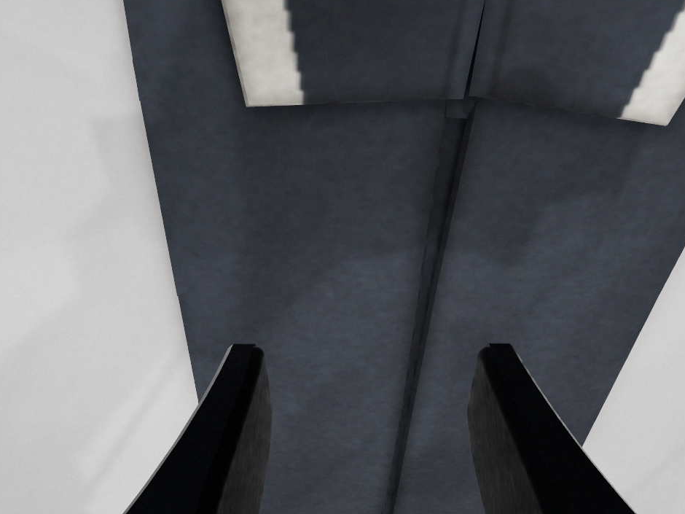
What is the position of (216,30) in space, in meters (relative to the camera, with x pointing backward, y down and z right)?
(-0.138, -0.056, -0.031)

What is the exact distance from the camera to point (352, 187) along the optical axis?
0.165 metres

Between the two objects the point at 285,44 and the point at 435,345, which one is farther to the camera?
the point at 435,345

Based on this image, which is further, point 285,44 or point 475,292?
point 475,292

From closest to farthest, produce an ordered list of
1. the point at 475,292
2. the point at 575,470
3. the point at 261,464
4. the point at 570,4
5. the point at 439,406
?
the point at 575,470 < the point at 261,464 < the point at 570,4 < the point at 475,292 < the point at 439,406

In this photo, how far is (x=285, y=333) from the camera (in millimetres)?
199

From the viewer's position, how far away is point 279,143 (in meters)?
0.156

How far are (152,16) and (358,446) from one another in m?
0.182

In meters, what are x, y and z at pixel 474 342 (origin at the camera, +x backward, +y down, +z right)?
(-0.205, 0.031, 0.049)

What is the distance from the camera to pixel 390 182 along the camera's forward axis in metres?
0.164

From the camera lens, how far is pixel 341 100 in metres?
0.145

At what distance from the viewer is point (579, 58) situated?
14.0 centimetres

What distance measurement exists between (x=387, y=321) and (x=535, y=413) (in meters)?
0.110

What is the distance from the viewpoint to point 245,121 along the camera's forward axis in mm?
152

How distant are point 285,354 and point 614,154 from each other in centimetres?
12.8

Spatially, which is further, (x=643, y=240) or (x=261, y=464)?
(x=643, y=240)

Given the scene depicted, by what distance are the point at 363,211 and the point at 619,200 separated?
0.259ft

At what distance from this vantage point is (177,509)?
2.90 inches

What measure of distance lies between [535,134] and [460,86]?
0.028 meters

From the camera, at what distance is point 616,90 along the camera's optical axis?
145 millimetres

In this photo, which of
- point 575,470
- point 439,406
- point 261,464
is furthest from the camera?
point 439,406

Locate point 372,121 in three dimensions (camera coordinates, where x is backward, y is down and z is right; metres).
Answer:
(-0.153, -0.037, 0.008)

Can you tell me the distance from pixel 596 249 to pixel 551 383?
0.214 ft
